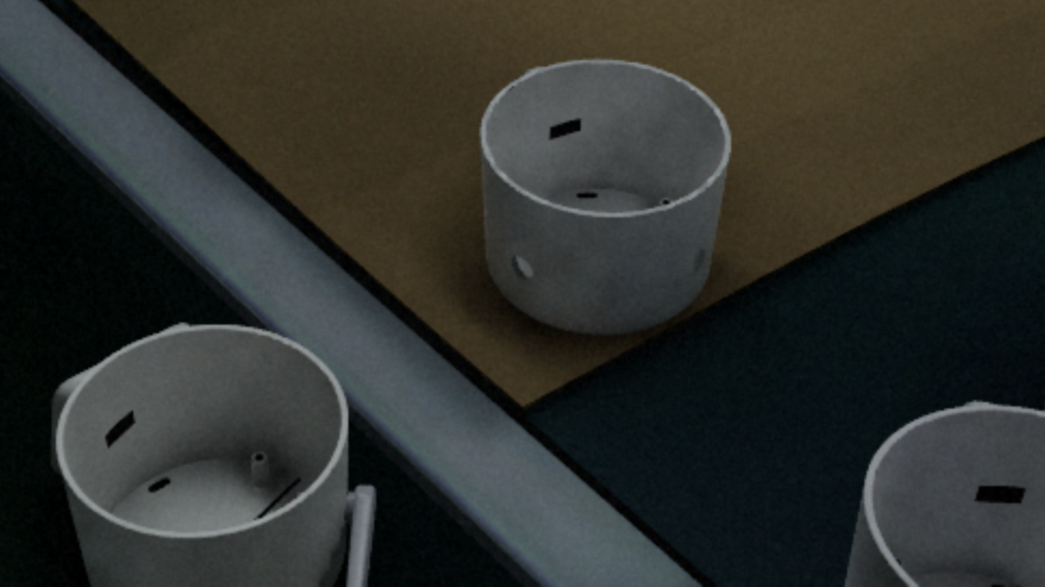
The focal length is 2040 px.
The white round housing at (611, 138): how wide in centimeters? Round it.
8 centimetres
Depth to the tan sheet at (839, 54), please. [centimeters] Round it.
86 centimetres
